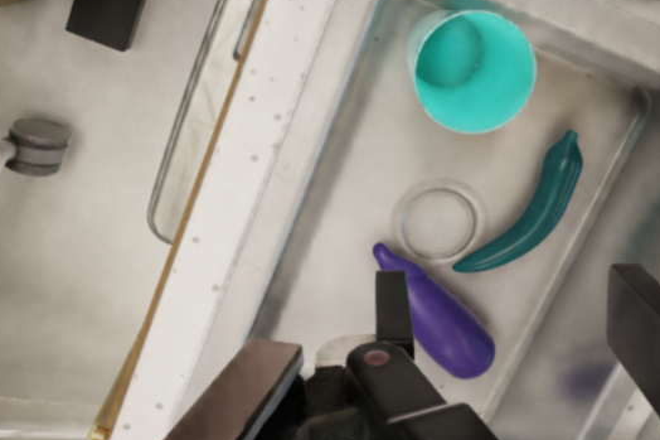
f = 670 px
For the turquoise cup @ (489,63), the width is 4.9 centimetres.
